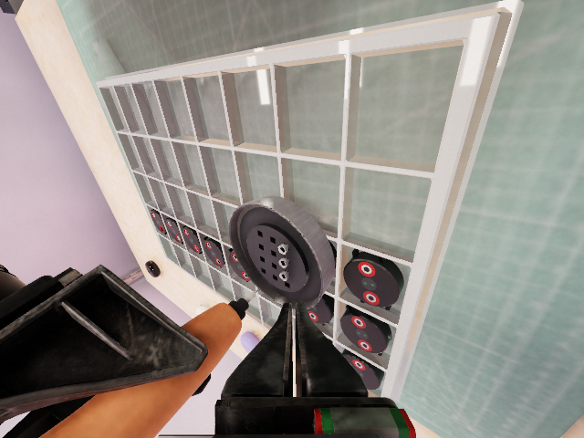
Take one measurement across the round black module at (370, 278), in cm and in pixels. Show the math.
True span ≈ 4.5 cm
Edge pixels: (344, 270), (402, 289)
Span in the image = √((402 − 344)² + (289 − 270)²) = 61 px
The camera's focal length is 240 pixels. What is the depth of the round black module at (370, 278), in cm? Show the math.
Depth = focal length × true span / span in the image = 240 × 4.5 / 61 = 17.7 cm
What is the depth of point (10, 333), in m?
0.107
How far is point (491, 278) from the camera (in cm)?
14.7
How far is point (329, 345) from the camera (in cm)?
11.0
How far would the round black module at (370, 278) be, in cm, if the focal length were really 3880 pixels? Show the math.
Depth = focal length × true span / span in the image = 3880 × 4.5 / 61 = 286.2 cm
